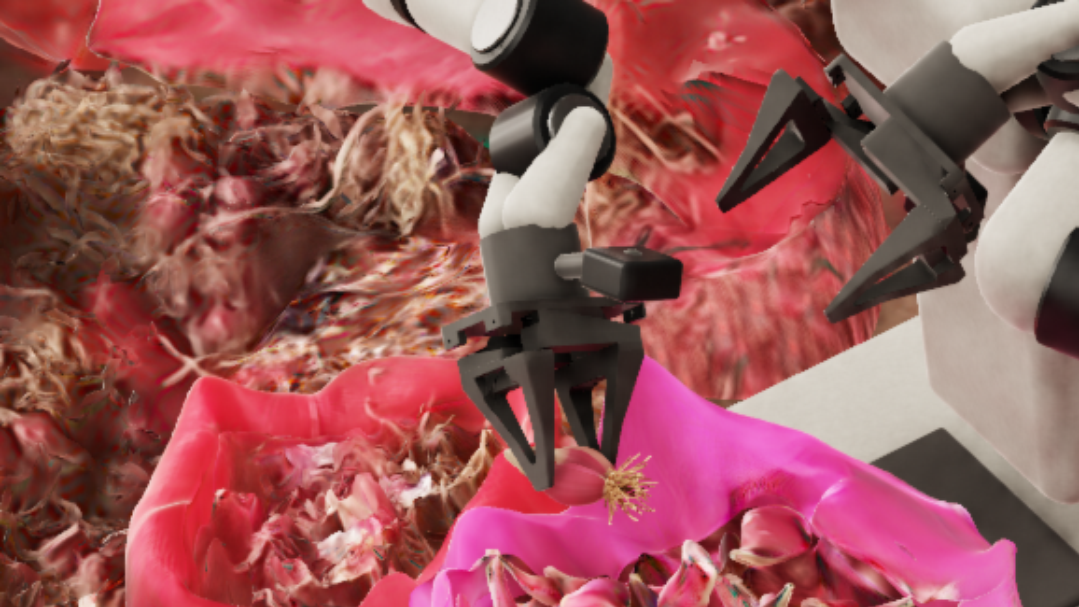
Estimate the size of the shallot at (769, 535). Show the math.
True size ~ 4.3 cm
Endpoints: (741, 535), (812, 535)
Size in pixels = 812 - 741 = 71 px
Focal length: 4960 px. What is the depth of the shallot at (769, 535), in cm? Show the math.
Depth = focal length * true size / size in pixels = 4960 * 4.3 / 71 = 300.4 cm
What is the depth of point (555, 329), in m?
2.759
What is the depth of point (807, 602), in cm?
285.1
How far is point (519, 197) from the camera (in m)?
2.778
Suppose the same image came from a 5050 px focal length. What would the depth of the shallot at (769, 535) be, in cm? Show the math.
Depth = focal length * true size / size in pixels = 5050 * 4.3 / 71 = 305.8 cm
